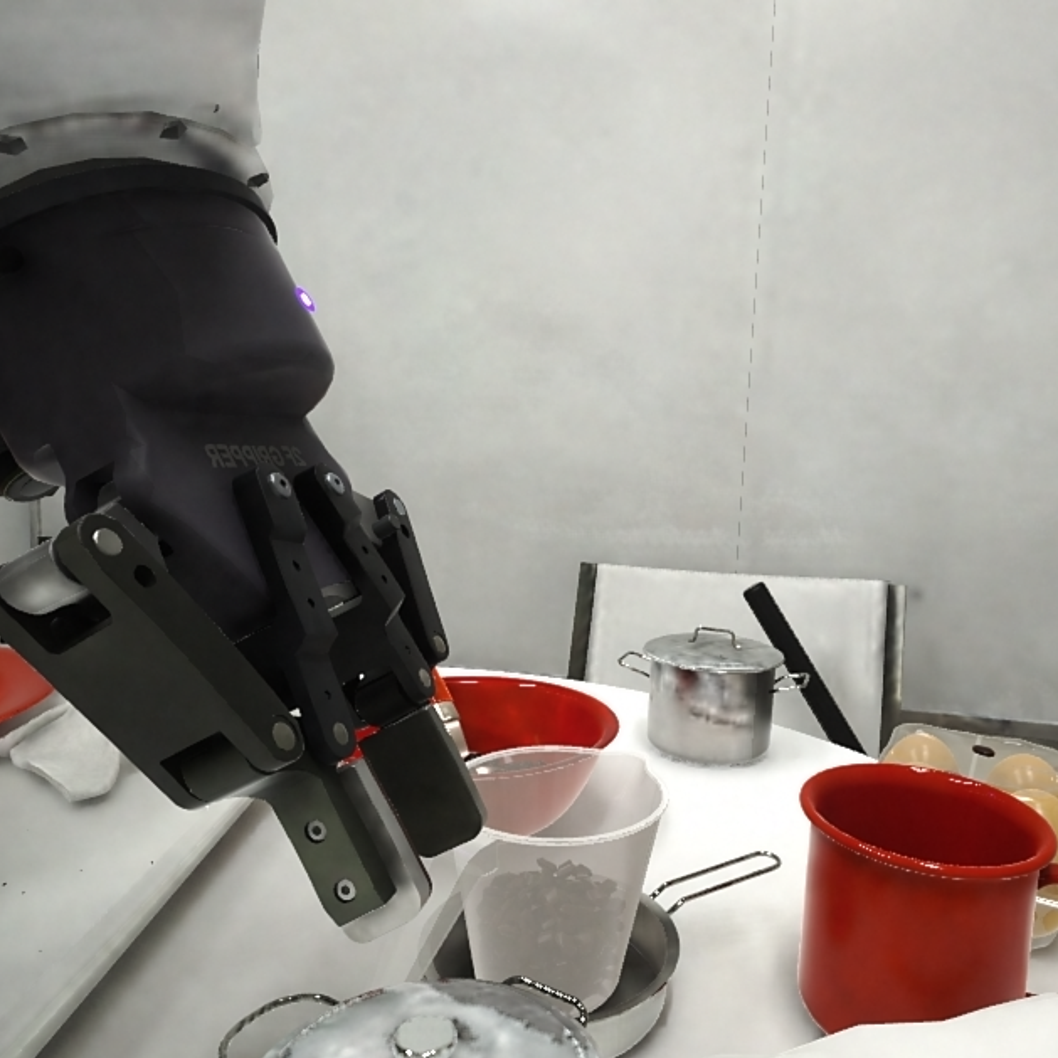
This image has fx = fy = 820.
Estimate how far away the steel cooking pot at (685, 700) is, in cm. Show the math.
True span ≈ 6.3 cm
Opposite edges: (705, 763), (713, 671)
Span in the image = √((713 − 705)² + (763 − 671)²) = 92 px
Depth = focal length × true span / span in the image = 820 × 6.3 / 92 = 56.2 cm
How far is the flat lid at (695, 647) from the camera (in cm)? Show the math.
True span ≈ 9.8 cm
Opposite edges: (647, 641), (783, 658)
Span in the image = √((783 − 647)² + (658 − 641)²) = 137 px
Depth = focal length × true span / span in the image = 820 × 9.8 / 137 = 58.7 cm
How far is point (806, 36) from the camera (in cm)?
114.3
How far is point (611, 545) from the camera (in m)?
1.26
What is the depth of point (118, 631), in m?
0.15
